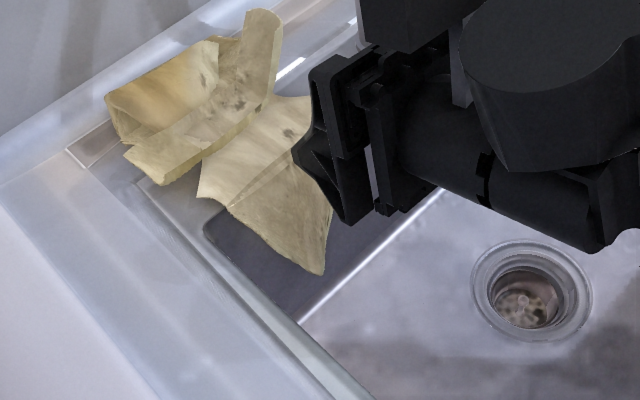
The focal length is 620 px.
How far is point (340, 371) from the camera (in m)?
0.361
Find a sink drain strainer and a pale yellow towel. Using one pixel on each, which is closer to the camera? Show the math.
Sink drain strainer: at (537, 303), depth ≈ 65.3 cm
Pale yellow towel: at (170, 124), depth ≈ 47.3 cm
Depths: 47.3 < 65.3
Closer: pale yellow towel
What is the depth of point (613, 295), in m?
0.595
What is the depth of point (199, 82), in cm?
49.2
